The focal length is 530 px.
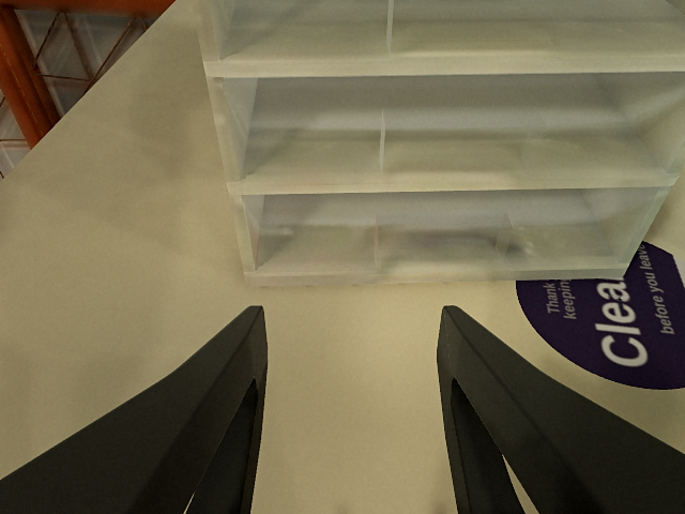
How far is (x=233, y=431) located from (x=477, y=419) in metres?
0.044

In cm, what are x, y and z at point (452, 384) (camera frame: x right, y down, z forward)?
(2.0, 2.3, 9.8)

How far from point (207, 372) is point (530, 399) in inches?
1.68

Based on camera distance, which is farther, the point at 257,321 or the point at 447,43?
the point at 447,43

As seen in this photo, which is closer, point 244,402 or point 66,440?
point 66,440

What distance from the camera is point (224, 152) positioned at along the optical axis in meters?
0.254

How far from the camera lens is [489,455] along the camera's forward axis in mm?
92

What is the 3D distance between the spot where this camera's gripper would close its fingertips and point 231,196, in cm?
17.9

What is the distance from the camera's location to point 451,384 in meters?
0.098

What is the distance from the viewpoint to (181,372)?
0.074 m

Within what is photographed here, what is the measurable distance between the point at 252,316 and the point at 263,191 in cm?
17.5

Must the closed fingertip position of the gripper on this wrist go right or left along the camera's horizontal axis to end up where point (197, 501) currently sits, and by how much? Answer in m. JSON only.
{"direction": "left", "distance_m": 0.026}

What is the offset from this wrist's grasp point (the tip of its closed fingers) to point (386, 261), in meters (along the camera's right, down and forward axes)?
(0.024, -0.012, 0.209)

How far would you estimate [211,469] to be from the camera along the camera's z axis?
0.298 ft

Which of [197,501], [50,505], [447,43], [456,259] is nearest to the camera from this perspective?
[50,505]

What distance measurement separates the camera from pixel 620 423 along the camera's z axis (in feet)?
0.197

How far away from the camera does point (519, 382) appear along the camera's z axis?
0.071 metres

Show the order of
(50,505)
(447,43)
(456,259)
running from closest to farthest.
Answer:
(50,505) → (447,43) → (456,259)

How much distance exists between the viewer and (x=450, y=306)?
104 millimetres

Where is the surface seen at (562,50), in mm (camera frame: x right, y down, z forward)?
(94, -88, 229)

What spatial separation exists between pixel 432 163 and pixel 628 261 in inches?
5.48

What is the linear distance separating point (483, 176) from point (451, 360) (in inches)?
7.45

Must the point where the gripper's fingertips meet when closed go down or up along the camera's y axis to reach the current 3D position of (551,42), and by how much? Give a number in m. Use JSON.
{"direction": "up", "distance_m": 0.109}

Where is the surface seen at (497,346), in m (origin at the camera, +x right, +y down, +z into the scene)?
(0.024, 0.014, 0.083)

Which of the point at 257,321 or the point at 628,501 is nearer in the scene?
the point at 628,501

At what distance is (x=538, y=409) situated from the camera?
0.063 metres
